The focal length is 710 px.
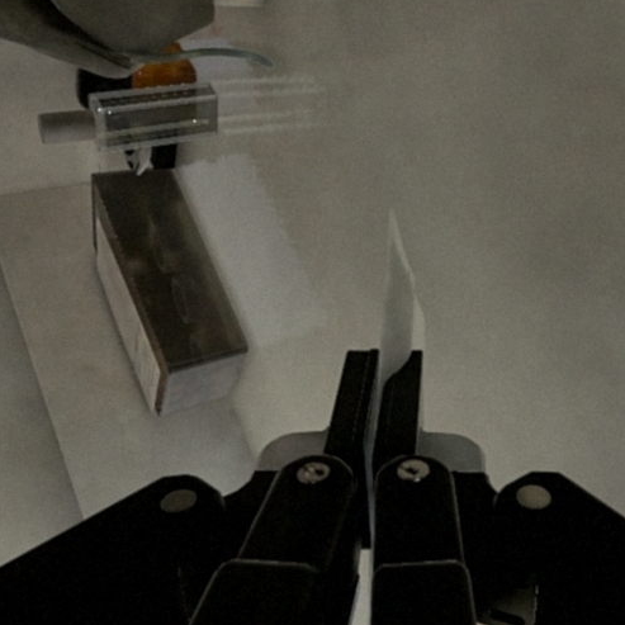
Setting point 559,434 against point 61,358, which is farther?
point 61,358

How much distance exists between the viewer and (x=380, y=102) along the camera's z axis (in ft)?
1.11

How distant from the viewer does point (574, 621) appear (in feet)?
0.34

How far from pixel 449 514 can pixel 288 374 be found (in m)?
0.47

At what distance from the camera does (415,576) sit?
8.3cm

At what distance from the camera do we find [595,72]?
216 millimetres

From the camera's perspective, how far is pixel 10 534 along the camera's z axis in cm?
66.4

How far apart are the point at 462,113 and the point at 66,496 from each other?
54.7 centimetres

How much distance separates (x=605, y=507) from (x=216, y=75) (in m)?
0.49

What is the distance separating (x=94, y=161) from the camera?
2.625ft

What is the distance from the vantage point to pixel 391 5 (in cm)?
31.2

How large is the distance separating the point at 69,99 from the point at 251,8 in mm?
318

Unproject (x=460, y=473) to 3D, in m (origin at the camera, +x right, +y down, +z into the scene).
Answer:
(0.025, 0.026, 0.113)

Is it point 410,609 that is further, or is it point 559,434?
point 559,434

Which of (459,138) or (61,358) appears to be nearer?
(459,138)

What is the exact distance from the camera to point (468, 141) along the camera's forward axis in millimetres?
285

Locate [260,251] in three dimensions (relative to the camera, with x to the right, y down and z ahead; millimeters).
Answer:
(-35, -45, 546)
